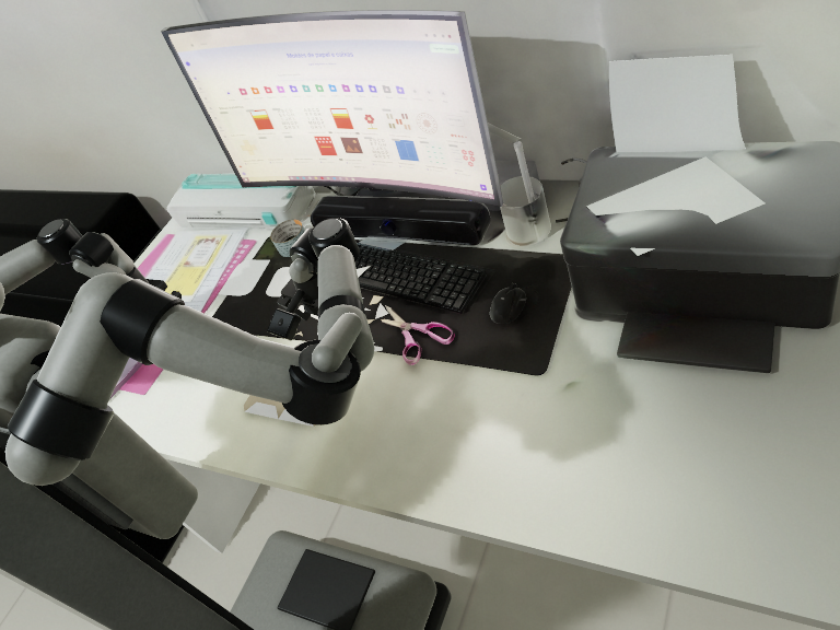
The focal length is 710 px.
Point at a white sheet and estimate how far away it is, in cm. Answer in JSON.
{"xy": [661, 103], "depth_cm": 118.4}
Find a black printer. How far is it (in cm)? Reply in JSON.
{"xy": [686, 310], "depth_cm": 113.9}
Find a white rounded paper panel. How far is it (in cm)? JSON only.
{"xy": [234, 283], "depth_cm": 157.6}
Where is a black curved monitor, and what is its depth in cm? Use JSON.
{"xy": [393, 115], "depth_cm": 126.9}
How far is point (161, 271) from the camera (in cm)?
169.0
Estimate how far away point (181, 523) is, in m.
1.098
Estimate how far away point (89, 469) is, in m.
0.942
